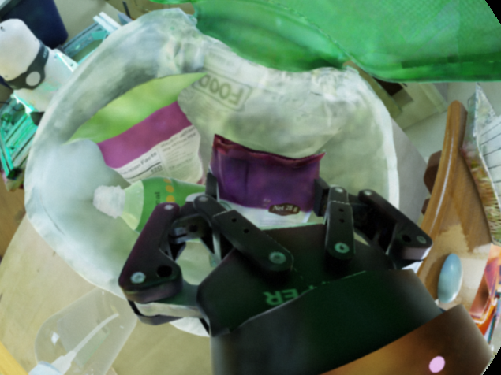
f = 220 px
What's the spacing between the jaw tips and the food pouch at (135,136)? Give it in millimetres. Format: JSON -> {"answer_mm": 105}
